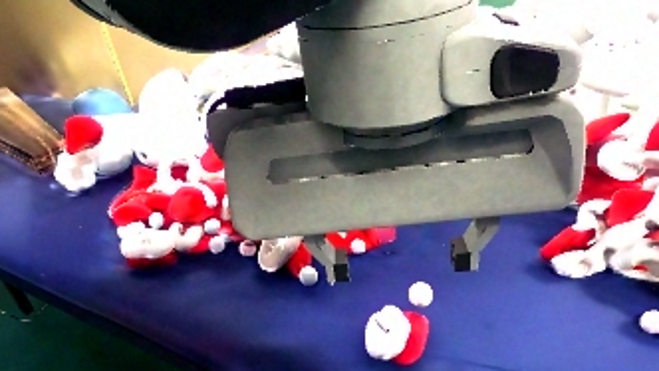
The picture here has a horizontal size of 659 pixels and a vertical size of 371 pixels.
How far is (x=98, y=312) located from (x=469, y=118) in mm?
357

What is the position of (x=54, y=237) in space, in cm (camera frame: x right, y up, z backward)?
(-31.7, -6.0, -55.9)

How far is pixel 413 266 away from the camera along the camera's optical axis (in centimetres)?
43.3

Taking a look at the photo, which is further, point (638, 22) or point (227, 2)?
point (638, 22)

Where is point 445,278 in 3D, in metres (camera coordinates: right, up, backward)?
(0.094, -0.078, -0.414)

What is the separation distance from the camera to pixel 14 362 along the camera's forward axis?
53.39 inches

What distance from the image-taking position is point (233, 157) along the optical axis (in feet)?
0.92

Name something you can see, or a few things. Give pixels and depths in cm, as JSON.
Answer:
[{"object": "white plush toy", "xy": [128, 133], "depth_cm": 71.3}]

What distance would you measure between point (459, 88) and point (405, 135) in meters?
0.03

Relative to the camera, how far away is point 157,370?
4.154 feet

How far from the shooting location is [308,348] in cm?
36.5

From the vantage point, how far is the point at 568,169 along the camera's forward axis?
280mm

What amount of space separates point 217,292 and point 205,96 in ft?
1.67

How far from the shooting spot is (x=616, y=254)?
0.40 metres

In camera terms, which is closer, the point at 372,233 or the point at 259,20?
the point at 259,20

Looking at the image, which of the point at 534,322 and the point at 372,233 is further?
the point at 372,233

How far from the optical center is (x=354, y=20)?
0.22 meters

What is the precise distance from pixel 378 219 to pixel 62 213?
47.5cm
